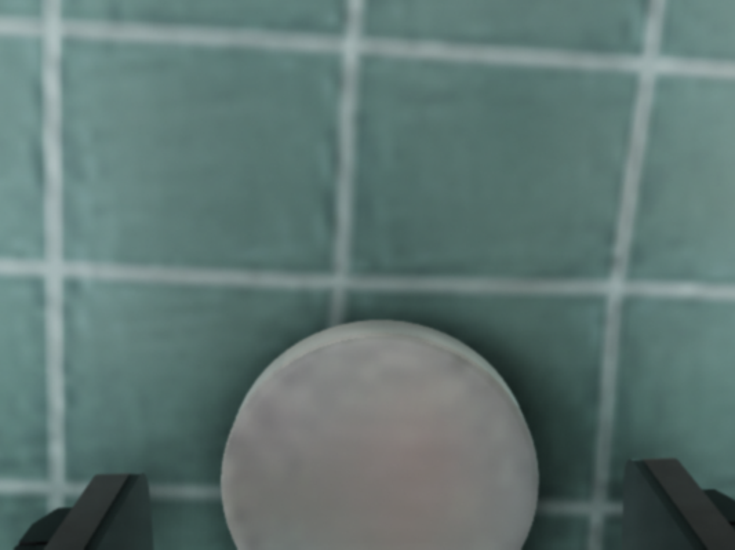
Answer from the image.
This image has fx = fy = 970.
- Along the approach axis only, how far from the fingertips to pixel x=7, y=195? I need it in centimetres. Leave out the unit.
= 2.0
- Along the approach axis only, how far from the fingertips to pixel x=3, y=444? I need it in centimetres. Leave out the unit.
= 2.0
- what in-plane offset gets the end effector aligned with pixel x=7, y=195 in the wrist cam view
I need it in centimetres. Leave out the unit. Use signs: + is right and up.
= [-6.2, 4.8]
- vertical gripper-frame offset to pixel x=3, y=444? I need it in centimetres. Leave out the unit. Positive means up.
= 0.5
- Test item: indicate whether pixel x=3, y=444 is located left or right of the gripper.
= left
